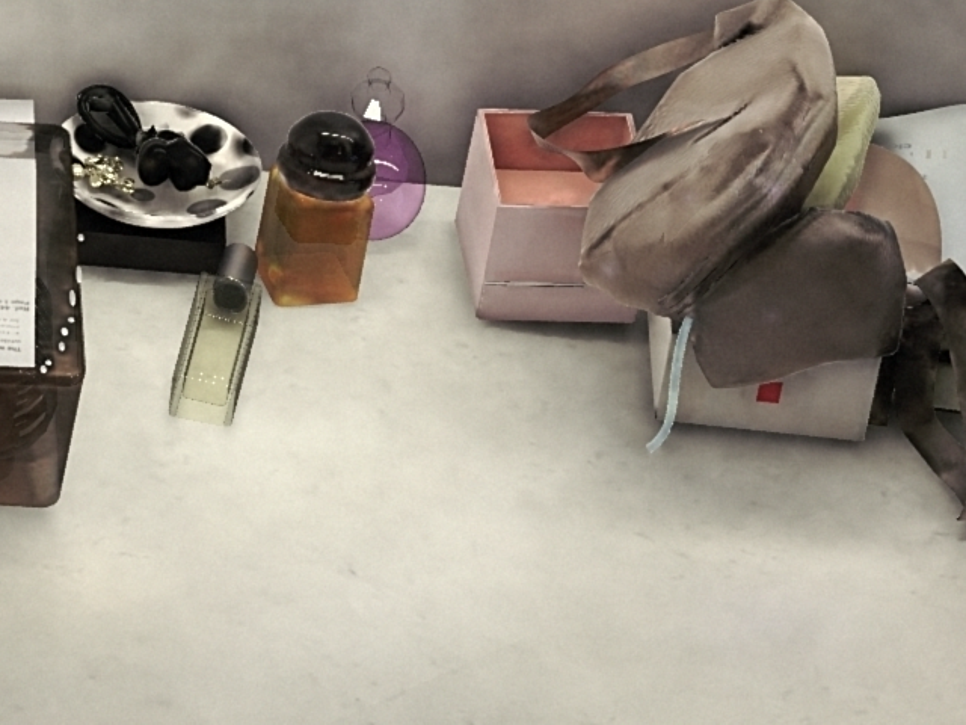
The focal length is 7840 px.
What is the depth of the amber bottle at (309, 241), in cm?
377.7
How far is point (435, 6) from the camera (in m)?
3.63
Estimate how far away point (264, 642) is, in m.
3.38
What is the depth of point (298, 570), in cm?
342.5
